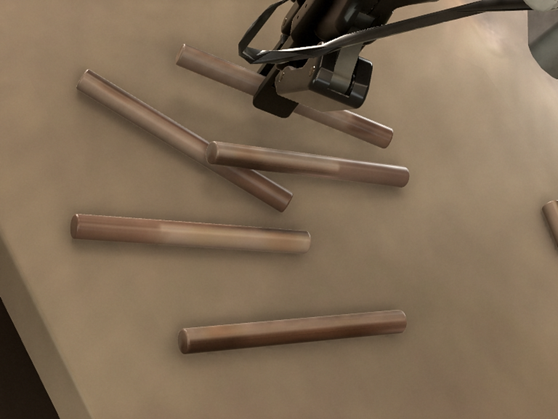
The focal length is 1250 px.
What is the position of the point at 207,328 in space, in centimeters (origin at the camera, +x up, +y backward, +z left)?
(-5.6, -59.0, 3.4)

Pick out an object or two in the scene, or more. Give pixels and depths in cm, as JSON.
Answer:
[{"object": "metal shaft", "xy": [243, 75], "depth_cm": 65.7}]

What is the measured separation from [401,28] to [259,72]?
13.4cm

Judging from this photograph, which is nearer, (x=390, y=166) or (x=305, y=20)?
(x=305, y=20)

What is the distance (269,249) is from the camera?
2.085 ft

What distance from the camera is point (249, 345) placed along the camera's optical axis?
59.9 cm

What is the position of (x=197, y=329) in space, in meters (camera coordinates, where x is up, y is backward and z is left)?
(-0.056, -0.587, 0.038)

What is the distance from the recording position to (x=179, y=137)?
2.113ft

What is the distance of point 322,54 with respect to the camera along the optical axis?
0.547 meters

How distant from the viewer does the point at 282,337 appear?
60.6 centimetres

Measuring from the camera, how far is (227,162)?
0.636 metres

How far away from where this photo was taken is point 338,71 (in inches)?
22.27

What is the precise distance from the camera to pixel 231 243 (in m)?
0.625

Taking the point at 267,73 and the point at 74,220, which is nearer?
the point at 74,220

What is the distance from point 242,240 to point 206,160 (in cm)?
4.9

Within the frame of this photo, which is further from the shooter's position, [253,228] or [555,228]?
[555,228]

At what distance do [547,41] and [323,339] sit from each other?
0.607ft

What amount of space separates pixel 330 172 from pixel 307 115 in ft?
0.107
